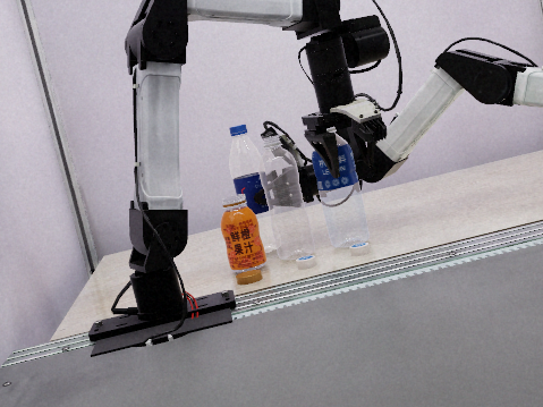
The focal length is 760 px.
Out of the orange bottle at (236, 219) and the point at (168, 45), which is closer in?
The point at (168, 45)
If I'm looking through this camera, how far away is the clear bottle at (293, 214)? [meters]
About 1.23 m
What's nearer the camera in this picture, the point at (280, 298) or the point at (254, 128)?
The point at (280, 298)
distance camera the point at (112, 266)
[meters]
About 1.58 m
